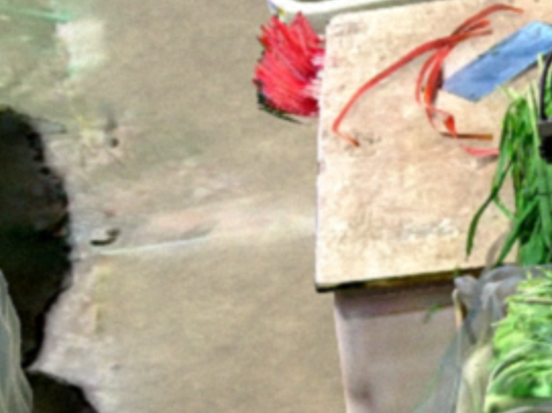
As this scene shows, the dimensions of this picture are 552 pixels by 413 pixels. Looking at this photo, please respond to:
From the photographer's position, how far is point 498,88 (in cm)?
466.8

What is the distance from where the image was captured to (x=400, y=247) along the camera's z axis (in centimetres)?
442.0

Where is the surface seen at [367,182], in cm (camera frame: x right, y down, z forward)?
(10.9, -2.9, 454.4)

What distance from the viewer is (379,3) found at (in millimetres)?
4956

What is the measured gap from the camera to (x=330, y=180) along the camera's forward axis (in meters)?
4.56

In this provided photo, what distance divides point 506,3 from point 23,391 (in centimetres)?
78.5

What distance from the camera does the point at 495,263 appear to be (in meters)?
4.30

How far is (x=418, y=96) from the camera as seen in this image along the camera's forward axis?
4.66m

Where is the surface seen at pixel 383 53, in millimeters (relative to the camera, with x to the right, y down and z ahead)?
(134, -190, 4776)

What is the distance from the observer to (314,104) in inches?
185.37

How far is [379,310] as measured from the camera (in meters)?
4.42
